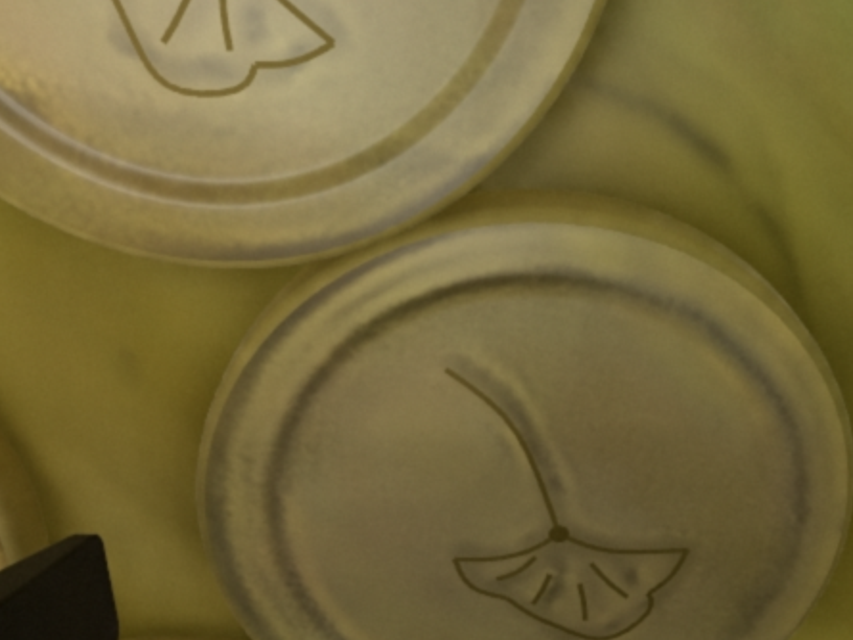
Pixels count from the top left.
I'd like the distance from the camera to the wooden coaster near (572,483). (Unit: centimeters) A rough figure will do. Tell me briefly.
Answer:
Estimated at 11 cm.
Determine, in the wrist camera frame, whether the TCP must shift up or down to point straight at the point at (806,386). Answer in a sentence.
Answer:
I'd say up.
what depth is the point at (806,386) at
(Unit: centimeters) A rough figure will do. Answer in a sentence.
Answer:
The depth is 11 cm.
teleop check: sideways distance from claw to the point at (806,386), in centimeters? A rough figure will do. Tell me briefly.
Answer:
For the point at (806,386): 3 cm right.
